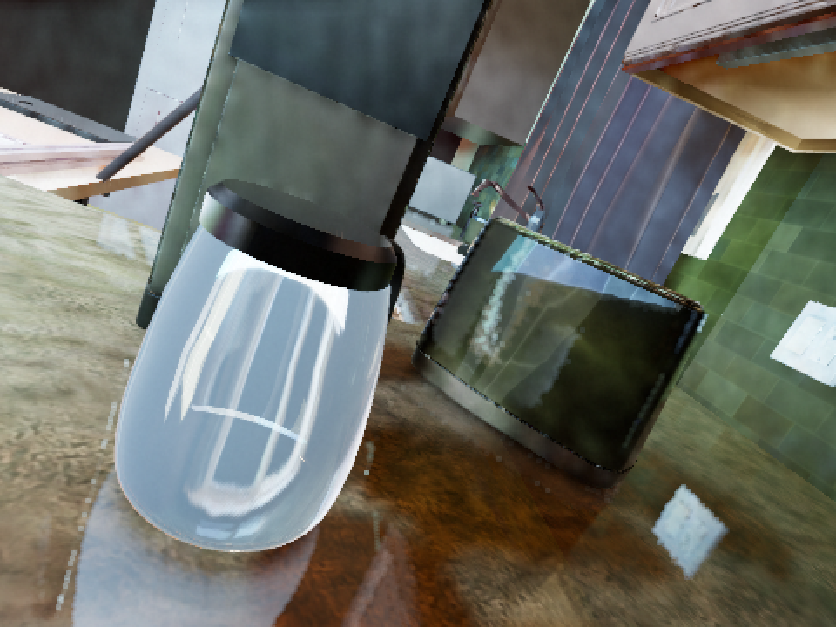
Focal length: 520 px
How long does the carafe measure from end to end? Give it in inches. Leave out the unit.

6.7

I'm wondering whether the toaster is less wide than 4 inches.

No.

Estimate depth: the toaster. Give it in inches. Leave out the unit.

18.2

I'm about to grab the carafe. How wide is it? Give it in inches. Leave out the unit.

4.5

